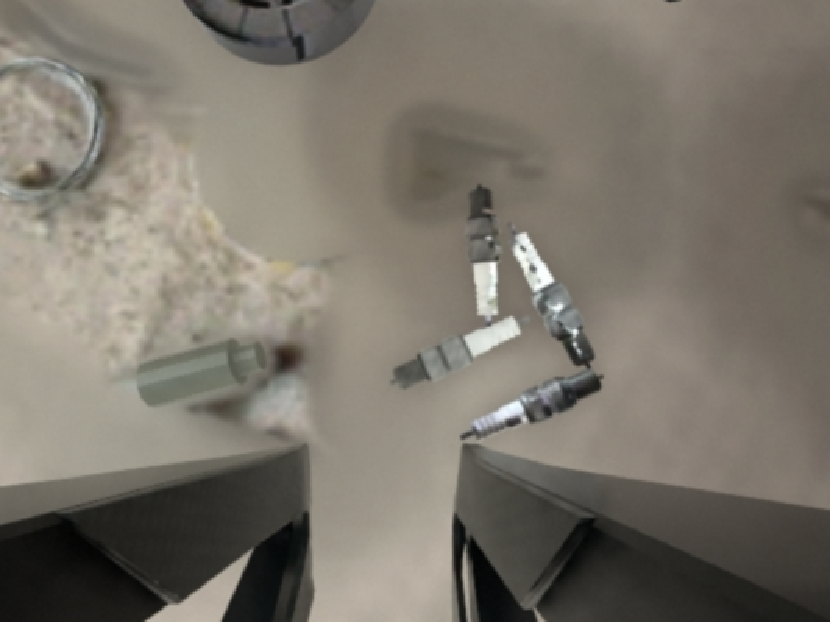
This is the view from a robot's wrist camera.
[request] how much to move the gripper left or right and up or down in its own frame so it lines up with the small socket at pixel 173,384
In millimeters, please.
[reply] Move the gripper 117 millimeters left and 44 millimeters down.
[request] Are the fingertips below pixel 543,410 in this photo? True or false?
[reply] True.
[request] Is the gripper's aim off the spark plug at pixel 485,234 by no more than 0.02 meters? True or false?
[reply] False.
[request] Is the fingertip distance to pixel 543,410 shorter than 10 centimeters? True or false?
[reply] False.
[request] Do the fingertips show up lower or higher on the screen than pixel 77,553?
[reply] In the frame, the fingertips appear higher than pixel 77,553.
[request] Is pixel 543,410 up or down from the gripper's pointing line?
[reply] For pointing at pixel 543,410, the required vertical shift in the end effector's frame is down.
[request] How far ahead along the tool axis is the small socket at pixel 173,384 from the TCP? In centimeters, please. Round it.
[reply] About 18 centimeters along the axis.
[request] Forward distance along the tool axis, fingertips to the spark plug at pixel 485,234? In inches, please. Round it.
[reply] Approximately 8 inches.
